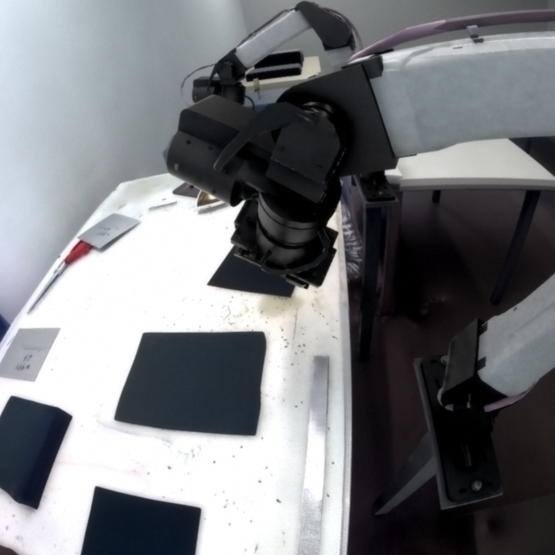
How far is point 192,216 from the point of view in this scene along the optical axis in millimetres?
807

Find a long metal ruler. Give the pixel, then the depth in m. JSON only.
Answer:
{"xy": [320, 380], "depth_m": 0.435}

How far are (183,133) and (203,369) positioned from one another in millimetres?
348

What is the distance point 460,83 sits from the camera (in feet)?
0.410

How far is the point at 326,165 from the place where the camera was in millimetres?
165

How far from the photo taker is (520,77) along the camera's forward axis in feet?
0.356

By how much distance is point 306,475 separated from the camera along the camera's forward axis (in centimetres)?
34.2

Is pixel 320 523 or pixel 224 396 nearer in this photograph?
pixel 320 523

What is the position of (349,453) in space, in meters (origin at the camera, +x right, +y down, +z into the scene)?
(0.088, 0.209, 0.357)

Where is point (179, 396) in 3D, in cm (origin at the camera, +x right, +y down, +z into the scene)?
(-13.9, 16.8, 44.1)

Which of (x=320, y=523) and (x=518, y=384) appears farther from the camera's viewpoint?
(x=320, y=523)

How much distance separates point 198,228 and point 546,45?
0.735 meters

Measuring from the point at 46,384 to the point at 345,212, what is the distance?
60.07 inches

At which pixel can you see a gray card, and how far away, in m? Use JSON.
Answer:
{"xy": [28, 345], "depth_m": 0.559}

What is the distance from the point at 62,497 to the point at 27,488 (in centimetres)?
5.7

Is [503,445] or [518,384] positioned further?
[503,445]

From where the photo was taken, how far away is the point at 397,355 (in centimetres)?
130.7

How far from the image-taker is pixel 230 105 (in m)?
0.222

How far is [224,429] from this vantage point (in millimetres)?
398
